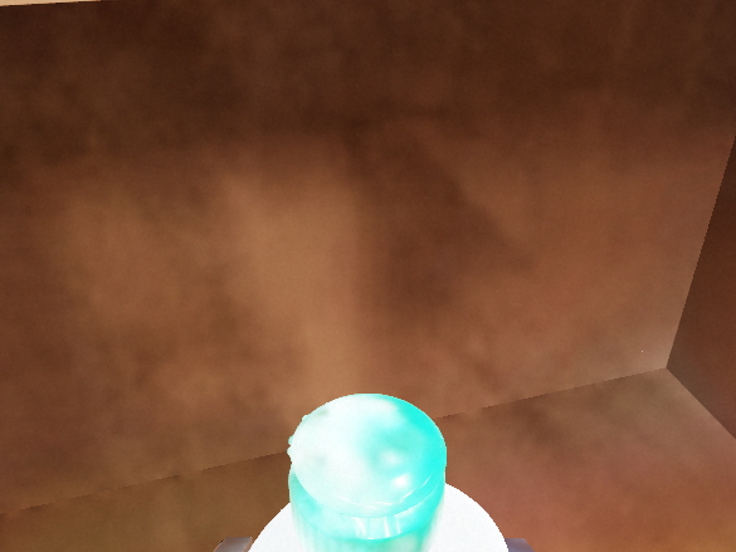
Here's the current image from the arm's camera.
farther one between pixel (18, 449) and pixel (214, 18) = pixel (18, 449)
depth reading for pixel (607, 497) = 16.6 inches
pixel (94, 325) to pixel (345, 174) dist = 6.2 inches
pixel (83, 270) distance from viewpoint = 13.8 inches
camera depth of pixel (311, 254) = 15.0 inches
